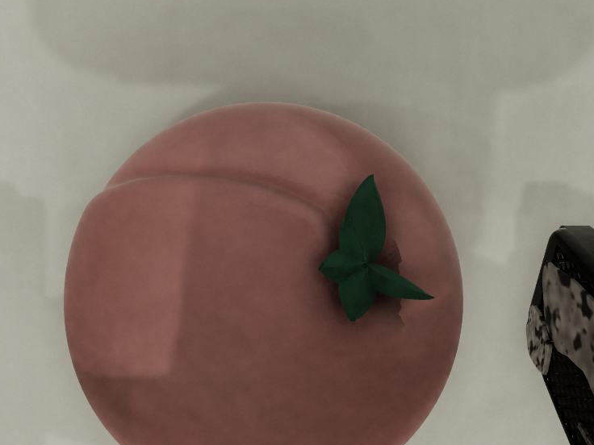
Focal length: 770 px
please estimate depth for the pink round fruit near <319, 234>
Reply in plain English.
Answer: Estimated at 99 millimeters.
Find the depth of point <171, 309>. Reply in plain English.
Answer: I'd say 97 millimeters.
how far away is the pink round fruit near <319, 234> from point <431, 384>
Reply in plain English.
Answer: About 29 millimeters, straight-line.
